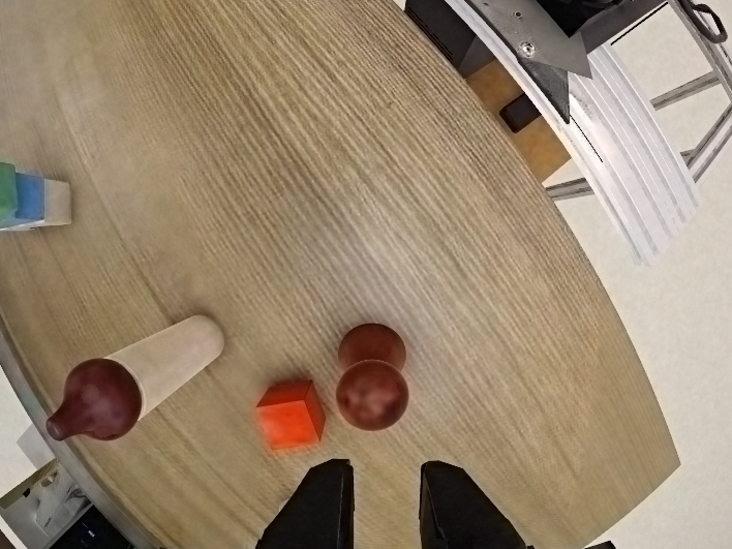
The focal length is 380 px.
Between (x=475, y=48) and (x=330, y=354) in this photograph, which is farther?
(x=475, y=48)

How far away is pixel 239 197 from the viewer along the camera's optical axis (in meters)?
0.207

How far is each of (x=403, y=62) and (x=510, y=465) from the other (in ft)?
0.884

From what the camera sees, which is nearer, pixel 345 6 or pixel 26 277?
pixel 345 6

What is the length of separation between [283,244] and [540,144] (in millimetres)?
720

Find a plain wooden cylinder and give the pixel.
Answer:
(170, 349)

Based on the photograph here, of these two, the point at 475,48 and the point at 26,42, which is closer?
the point at 26,42

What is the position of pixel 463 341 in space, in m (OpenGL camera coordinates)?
(0.057, -0.040, -0.214)

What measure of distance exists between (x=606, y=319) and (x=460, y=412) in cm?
11.3

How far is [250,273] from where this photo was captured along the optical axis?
8.32 inches

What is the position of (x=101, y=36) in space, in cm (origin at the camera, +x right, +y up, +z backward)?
(-20.4, 17.4, -19.5)

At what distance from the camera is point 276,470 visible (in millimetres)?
226

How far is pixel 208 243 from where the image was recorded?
21.0 centimetres

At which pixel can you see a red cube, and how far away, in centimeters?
(285, 409), 18.9 centimeters

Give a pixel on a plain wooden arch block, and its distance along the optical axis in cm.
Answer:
[56, 203], 19.2 cm

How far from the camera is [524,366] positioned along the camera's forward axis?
21.5 cm

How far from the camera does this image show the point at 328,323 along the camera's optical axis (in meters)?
0.214

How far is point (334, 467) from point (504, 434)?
0.171m

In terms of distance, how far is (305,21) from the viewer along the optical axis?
194 millimetres

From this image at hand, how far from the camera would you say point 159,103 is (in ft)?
0.658
